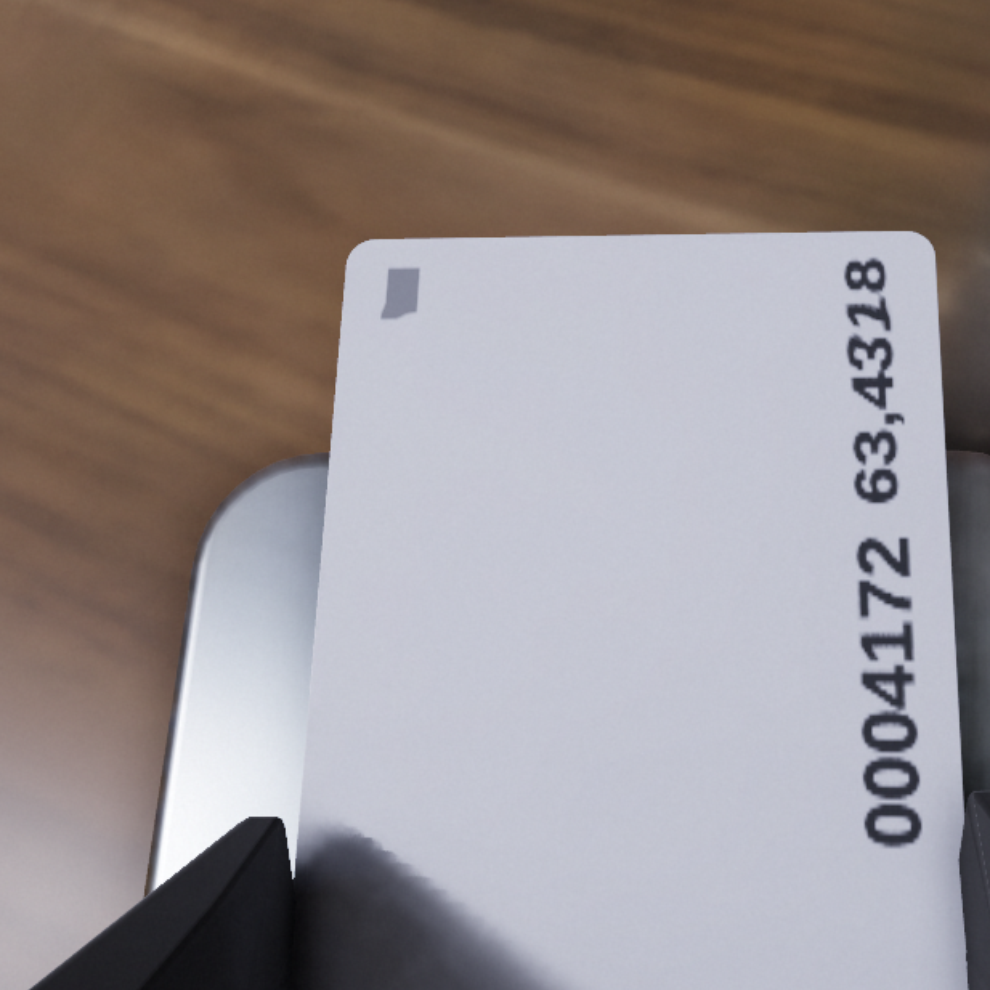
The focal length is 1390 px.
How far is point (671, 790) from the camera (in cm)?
11.3
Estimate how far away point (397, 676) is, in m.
0.117
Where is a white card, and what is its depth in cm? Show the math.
Position in the image: (506, 907)
Opposite edges: (303, 766), (962, 766)
Size in pixels = 962 - 303 = 659 px
Physical size ~ 5.4 cm
Distance from the camera = focal length * physical size / size in pixels = 1390 * 5.4 / 659 = 11.4 cm
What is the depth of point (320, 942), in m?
0.111
